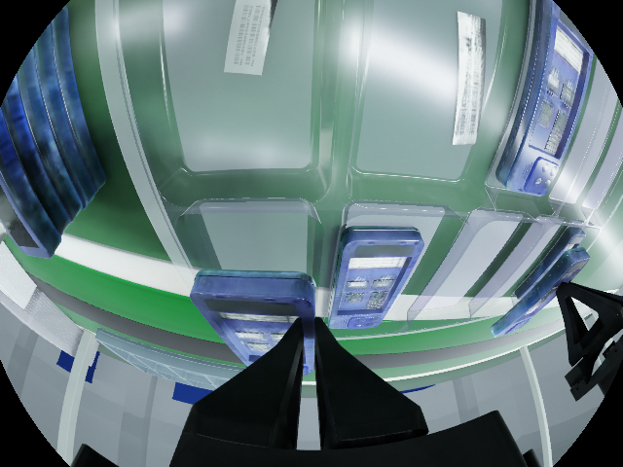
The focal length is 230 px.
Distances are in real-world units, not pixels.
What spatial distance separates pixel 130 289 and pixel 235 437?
263mm

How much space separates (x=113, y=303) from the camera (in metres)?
0.24

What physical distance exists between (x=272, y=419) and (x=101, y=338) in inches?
22.81

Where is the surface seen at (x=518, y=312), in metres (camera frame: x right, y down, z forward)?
(0.196, 0.075, 0.148)

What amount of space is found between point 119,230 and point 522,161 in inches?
11.15

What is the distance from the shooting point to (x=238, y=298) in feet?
0.28

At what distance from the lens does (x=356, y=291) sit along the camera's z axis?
17.9cm

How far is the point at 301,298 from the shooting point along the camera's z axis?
0.08 meters

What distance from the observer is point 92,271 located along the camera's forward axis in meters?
0.19

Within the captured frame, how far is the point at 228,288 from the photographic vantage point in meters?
0.09

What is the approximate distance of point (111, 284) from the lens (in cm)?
20.2

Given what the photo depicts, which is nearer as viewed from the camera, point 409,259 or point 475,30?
point 475,30

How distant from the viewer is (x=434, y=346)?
361 mm

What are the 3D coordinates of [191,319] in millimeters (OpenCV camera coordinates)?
(-149, 107, 247)

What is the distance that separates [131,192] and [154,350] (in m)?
0.42

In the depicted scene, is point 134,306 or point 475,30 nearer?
point 475,30

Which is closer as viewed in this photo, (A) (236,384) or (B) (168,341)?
(A) (236,384)

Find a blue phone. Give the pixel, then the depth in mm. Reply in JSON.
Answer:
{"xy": [362, 287], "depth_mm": 174}
